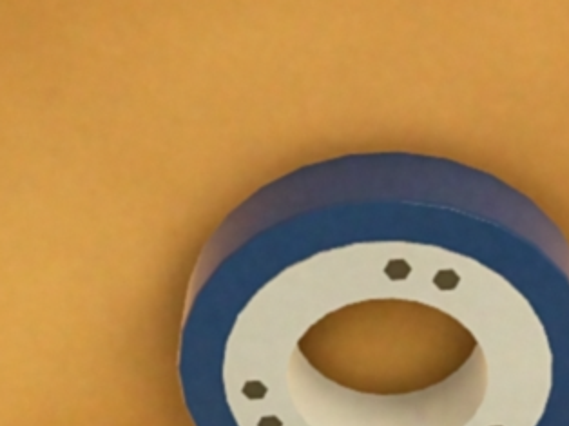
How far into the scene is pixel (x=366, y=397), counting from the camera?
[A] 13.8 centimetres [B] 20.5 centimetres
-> [B]
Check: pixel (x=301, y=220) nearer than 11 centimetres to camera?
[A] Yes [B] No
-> [B]
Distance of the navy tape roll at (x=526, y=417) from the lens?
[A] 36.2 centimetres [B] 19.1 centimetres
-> [B]
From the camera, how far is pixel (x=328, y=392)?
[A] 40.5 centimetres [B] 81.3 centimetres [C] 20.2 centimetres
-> [C]
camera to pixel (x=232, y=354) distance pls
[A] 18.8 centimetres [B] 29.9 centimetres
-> [A]
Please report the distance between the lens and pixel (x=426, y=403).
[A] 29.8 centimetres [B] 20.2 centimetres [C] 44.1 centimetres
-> [B]
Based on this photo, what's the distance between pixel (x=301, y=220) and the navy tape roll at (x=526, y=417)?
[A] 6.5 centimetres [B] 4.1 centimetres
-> [B]
